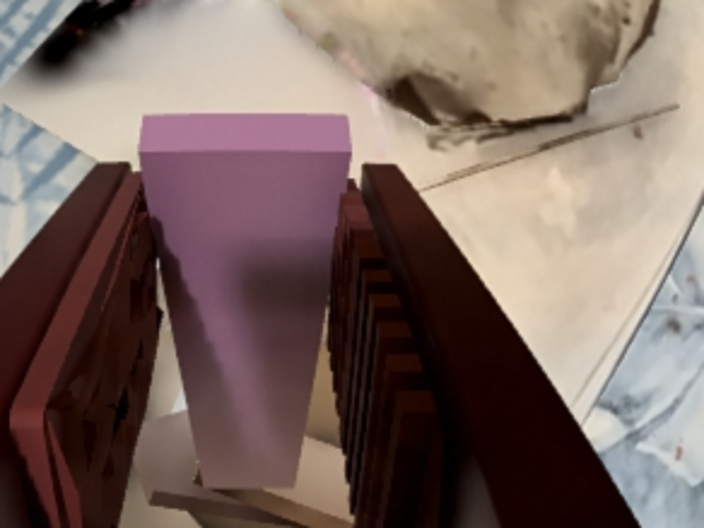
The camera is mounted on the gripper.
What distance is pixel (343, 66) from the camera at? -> Somewhere near 31.1 cm.
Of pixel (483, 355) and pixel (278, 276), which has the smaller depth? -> Closer: pixel (483, 355)
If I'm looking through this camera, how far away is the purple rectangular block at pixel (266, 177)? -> That's 6.8 cm.
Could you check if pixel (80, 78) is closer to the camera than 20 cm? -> No
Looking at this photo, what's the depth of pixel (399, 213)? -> Roughly 6.4 cm.
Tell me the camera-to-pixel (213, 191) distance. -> Roughly 6.9 cm.
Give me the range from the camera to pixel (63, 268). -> Around 5.0 cm.
